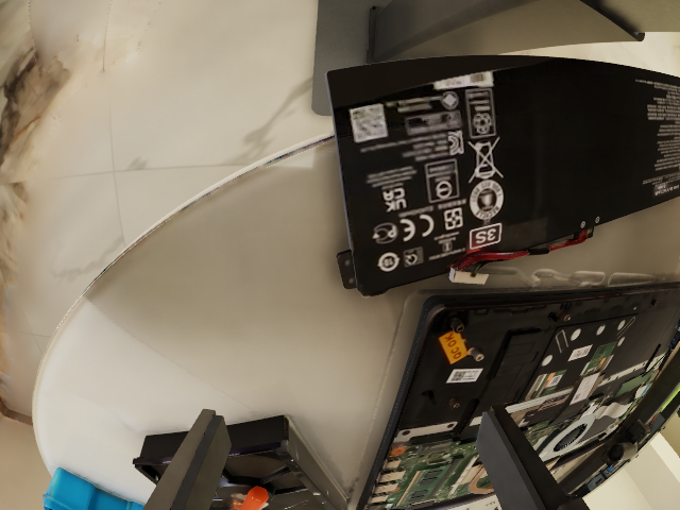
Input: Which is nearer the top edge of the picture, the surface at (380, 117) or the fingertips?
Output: the surface at (380, 117)
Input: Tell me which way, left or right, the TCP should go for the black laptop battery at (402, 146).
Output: right
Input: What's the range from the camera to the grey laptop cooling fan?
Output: 22.4 cm
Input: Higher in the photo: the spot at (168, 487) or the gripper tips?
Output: the gripper tips
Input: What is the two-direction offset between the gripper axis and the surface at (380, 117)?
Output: 0.9 cm to the right, then 9.3 cm up
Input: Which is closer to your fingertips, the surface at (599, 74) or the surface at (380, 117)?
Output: the surface at (380, 117)
